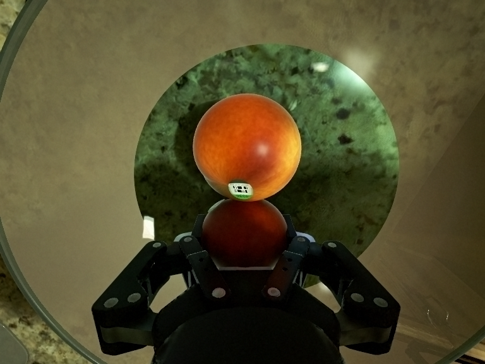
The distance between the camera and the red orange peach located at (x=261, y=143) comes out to 14 cm.
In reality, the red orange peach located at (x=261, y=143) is 7 cm wide.
